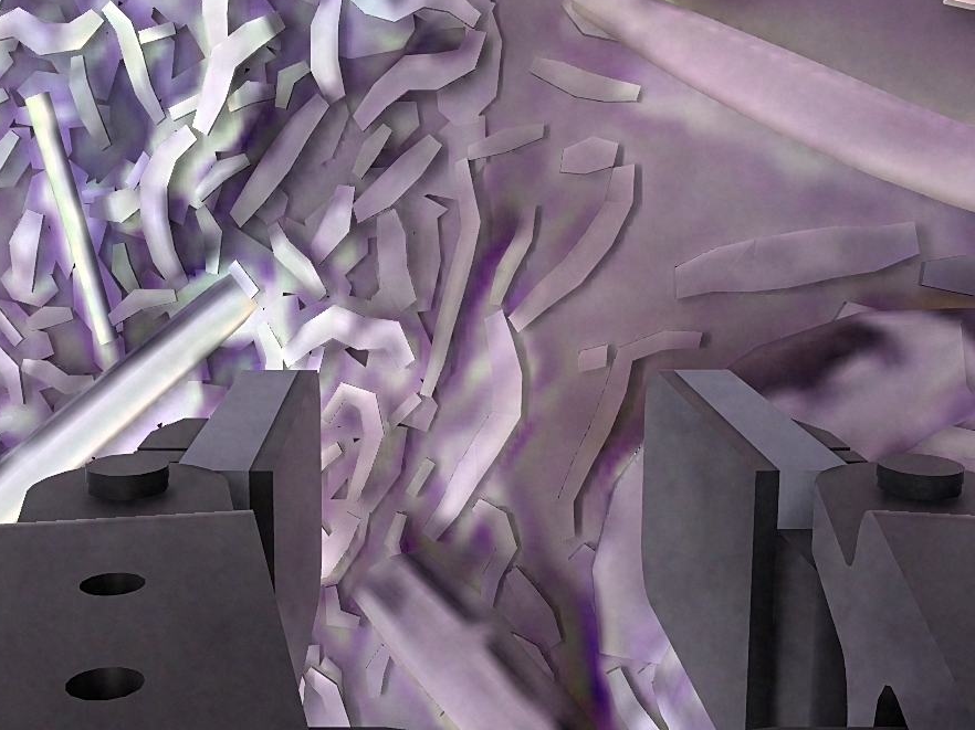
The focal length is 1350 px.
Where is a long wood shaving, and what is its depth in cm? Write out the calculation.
Location: (53, 149)
Edges: (59, 74), (78, 314)
Span in the image = sqrt((78 - 59)^2 + (314 - 74)^2) = 241 px
Real span: about 4.6 cm
Distance from the camera = focal length * real span / span in the image = 1350 * 4.6 / 241 = 25.8 cm
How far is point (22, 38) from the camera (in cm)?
24.8
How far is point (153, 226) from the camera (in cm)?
25.3
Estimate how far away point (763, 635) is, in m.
0.091
